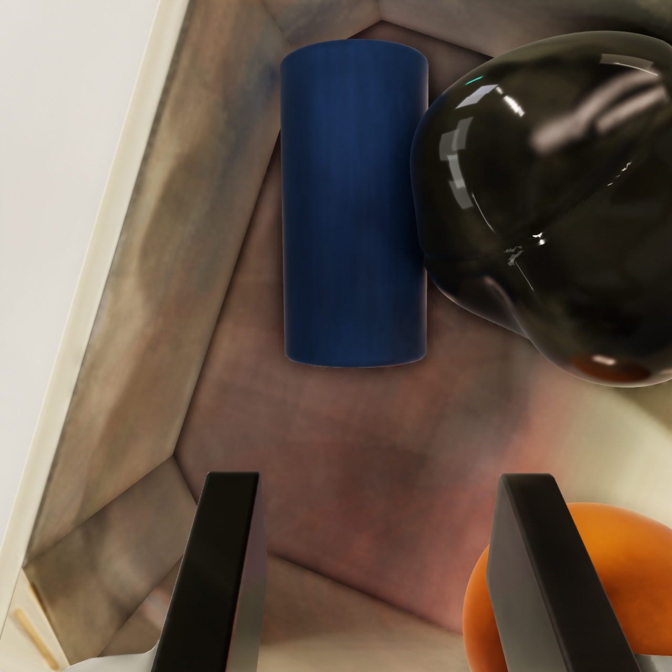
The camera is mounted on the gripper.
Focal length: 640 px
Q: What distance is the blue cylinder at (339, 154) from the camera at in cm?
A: Approximately 11.3 cm.
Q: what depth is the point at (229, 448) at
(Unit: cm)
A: Approximately 15.4 cm.
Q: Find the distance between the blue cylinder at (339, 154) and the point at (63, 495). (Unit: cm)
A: Approximately 7.3 cm.
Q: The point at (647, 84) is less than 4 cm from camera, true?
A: No.
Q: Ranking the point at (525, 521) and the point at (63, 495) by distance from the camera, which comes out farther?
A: The point at (63, 495).
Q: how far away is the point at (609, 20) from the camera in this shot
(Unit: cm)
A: Approximately 9.9 cm.
